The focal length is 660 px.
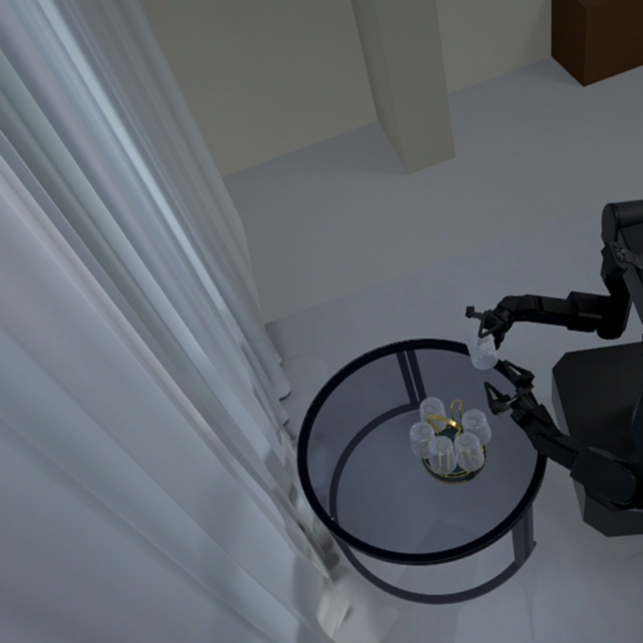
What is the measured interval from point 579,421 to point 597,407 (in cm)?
8.2

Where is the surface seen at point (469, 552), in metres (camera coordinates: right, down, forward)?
(0.415, 0.646, 1.844)

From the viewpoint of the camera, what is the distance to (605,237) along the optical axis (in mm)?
1815

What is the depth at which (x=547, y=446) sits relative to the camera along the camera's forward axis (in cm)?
170.5

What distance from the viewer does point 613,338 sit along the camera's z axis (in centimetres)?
202.9

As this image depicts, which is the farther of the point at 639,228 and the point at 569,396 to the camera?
the point at 569,396

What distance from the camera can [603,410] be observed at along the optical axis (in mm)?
2205

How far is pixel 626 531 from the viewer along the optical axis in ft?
6.932

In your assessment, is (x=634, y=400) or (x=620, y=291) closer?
(x=620, y=291)

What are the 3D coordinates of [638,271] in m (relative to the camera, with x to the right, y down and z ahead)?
(0.769, -0.121, 1.597)

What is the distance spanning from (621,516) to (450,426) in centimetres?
58.3

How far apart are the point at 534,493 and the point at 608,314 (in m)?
0.578

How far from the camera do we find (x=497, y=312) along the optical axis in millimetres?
1965

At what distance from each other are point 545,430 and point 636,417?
0.260m

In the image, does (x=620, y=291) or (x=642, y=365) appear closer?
(x=620, y=291)

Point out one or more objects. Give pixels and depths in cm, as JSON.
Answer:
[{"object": "clear glass", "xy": [483, 346], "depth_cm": 187.2}]

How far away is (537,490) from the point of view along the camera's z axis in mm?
1904

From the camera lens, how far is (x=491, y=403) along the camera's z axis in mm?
1851
